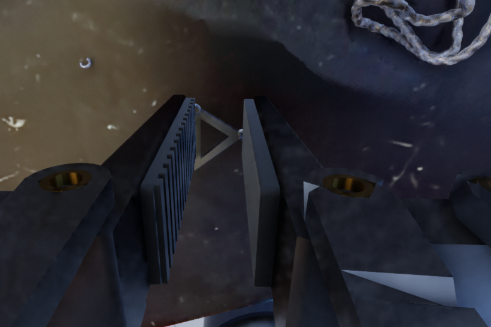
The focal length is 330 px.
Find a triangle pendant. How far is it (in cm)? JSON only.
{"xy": [233, 133], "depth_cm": 11.2}
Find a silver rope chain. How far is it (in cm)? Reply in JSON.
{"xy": [420, 53], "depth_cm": 11.2}
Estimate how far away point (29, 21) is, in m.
0.118
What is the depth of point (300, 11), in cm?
11.6
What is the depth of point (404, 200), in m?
0.047
